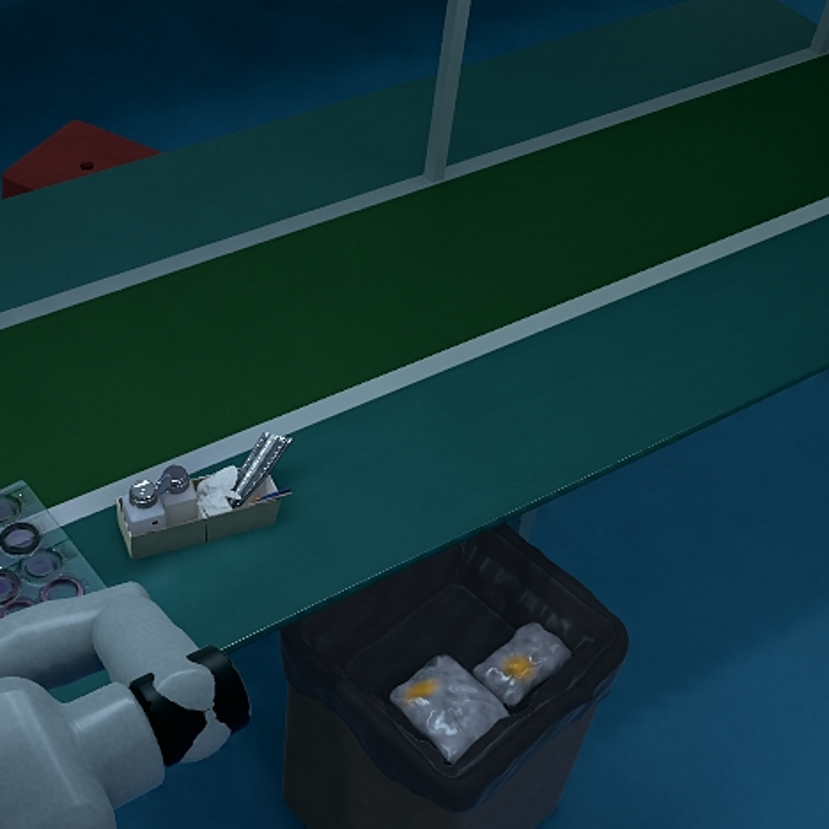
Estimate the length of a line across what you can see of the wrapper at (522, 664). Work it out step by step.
True size ≈ 8.2 cm
Opposite edges: (504, 644), (538, 683)
Size in the image = √((538 − 504)² + (683 − 644)²) = 52 px
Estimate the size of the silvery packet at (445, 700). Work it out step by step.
True size ≈ 14.0 cm
Opposite edges: (419, 671), (478, 738)
Size in the image = √((478 − 419)² + (738 − 671)²) = 89 px
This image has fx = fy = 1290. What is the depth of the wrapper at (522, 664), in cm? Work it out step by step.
Depth = focal length × true size ÷ size in the image = 1290 × 8.2 ÷ 52 = 203.4 cm
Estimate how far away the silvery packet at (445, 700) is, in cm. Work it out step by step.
Depth = focal length × true size ÷ size in the image = 1290 × 14.0 ÷ 89 = 202.9 cm
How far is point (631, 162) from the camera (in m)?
2.63
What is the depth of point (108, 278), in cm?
227.0
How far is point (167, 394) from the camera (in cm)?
208.0
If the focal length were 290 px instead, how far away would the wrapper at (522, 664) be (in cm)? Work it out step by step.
Depth = focal length × true size ÷ size in the image = 290 × 8.2 ÷ 52 = 45.7 cm
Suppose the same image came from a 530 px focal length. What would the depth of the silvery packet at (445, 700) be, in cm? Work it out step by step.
Depth = focal length × true size ÷ size in the image = 530 × 14.0 ÷ 89 = 83.4 cm
